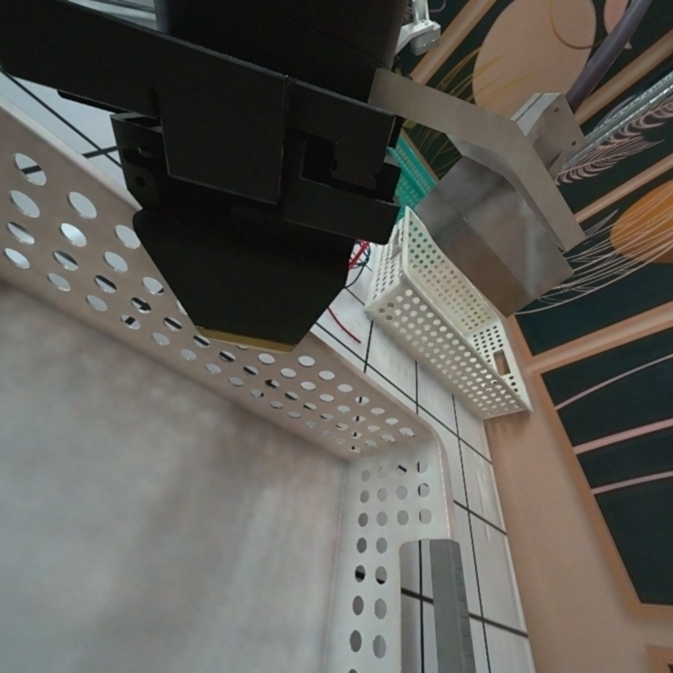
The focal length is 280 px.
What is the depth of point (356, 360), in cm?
32.8
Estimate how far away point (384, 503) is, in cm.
19.0
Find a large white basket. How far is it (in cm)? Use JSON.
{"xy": [445, 358], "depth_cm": 41.4}
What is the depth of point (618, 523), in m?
0.331
